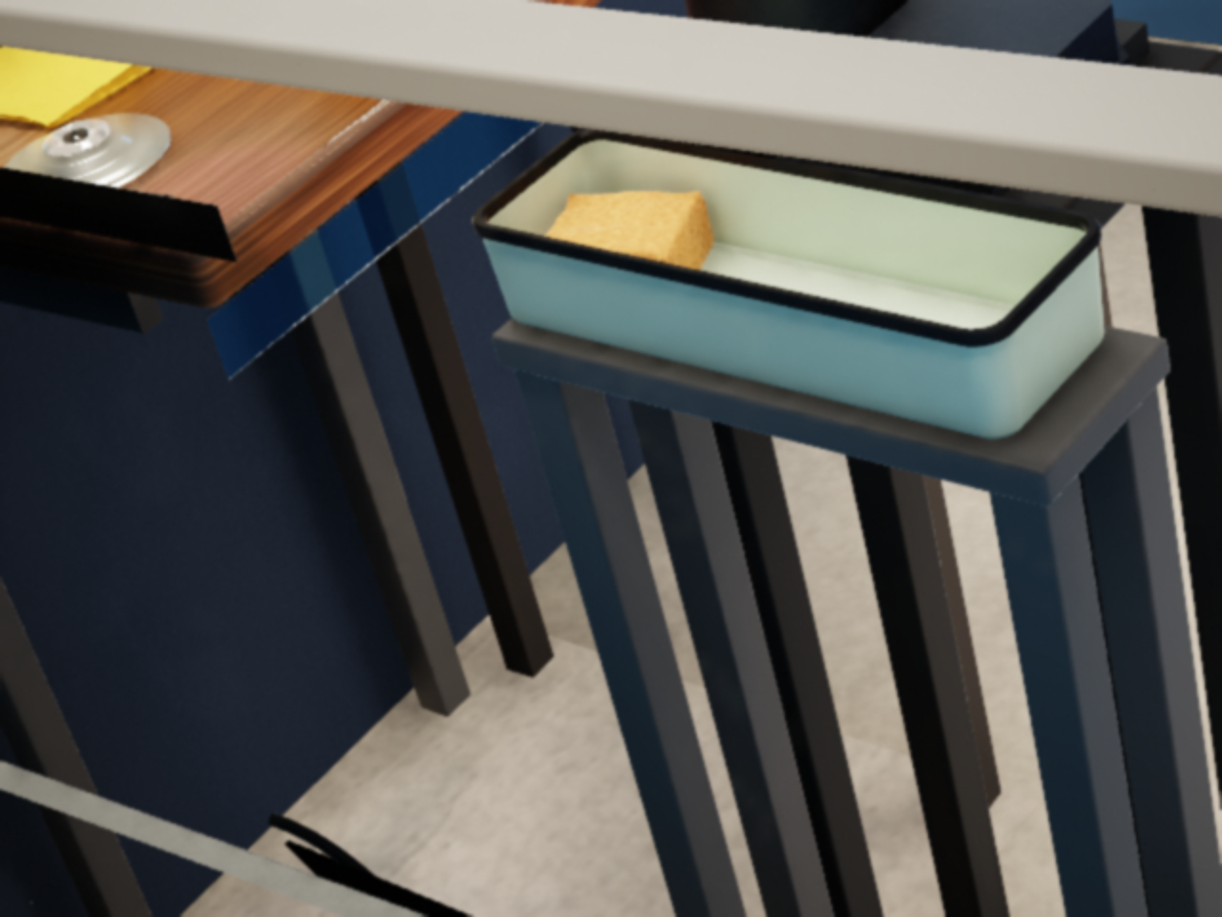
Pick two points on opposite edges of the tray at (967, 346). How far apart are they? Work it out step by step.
Physical size ≈ 29.7 cm
Edge pixels: (472, 221), (1103, 337)
Size in pixels = √((1103 - 472)² + (337 - 221)²) = 642 px
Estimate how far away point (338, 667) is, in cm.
204.3
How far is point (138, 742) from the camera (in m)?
1.894
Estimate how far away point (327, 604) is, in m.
2.019
